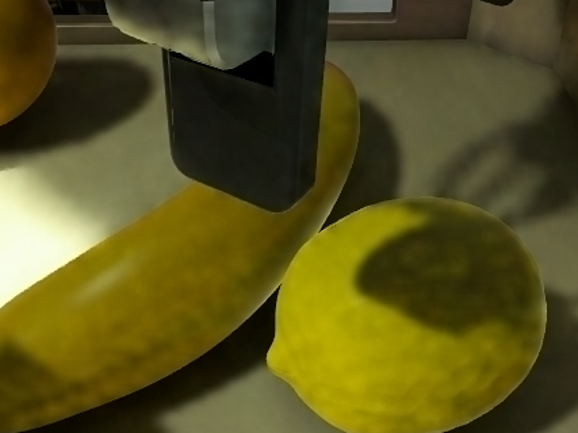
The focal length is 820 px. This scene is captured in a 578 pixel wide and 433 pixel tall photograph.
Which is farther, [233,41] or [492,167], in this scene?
[492,167]

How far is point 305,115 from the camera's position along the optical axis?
0.107 m

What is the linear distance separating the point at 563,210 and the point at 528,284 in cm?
9.7

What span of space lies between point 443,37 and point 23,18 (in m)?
0.170

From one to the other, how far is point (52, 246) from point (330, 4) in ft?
5.370

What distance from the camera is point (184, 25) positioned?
89 mm

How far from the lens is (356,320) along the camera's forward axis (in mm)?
161

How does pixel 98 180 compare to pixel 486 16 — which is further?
pixel 486 16

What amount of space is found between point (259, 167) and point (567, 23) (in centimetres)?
23.6

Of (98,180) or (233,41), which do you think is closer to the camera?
(233,41)

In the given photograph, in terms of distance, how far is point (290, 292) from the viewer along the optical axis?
17.4 centimetres

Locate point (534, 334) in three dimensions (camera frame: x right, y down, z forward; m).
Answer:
(0.051, 0.025, 0.168)

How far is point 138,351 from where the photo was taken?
7.01 inches

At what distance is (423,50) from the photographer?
1.103 ft

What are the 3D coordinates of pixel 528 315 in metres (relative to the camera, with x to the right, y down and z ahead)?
(0.049, 0.021, 0.166)

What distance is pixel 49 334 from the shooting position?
0.173 m

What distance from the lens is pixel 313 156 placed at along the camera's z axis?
0.375 ft
